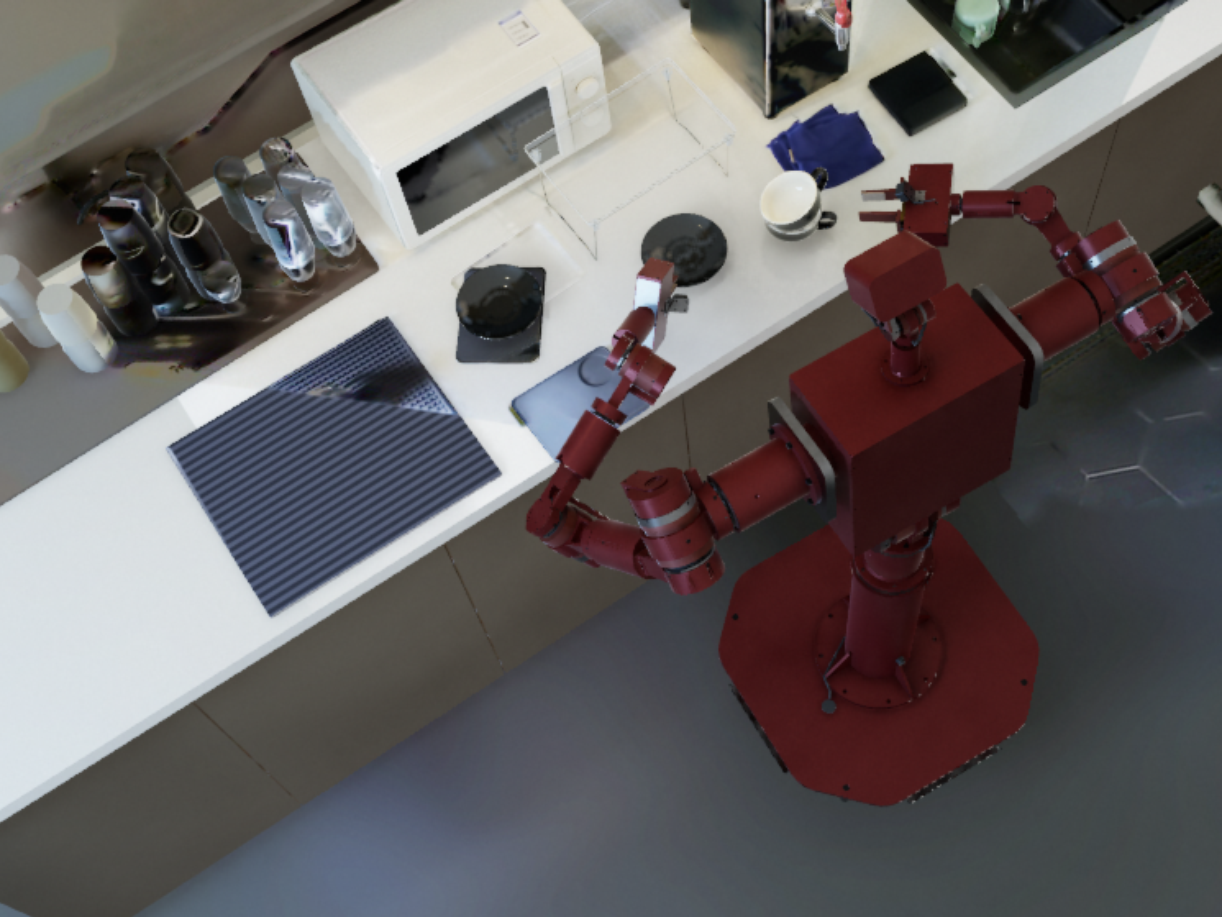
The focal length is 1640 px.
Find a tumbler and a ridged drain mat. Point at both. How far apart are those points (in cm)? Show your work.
Tumbler: pixel (322, 197), depth ≈ 278.1 cm
Ridged drain mat: pixel (264, 481), depth ≈ 279.6 cm
Difference across the image ≈ 49.0 cm
Depth difference = 279.6 − 278.1 = 1.5 cm
Distance = √(difference across the image² + depth difference²) = √(49.0² + 1.5²) = 49.0 cm
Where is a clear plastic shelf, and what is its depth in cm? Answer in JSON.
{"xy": [668, 122], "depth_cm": 287.7}
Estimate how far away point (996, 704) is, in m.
3.210
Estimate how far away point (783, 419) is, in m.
2.311
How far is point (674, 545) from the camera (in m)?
2.289
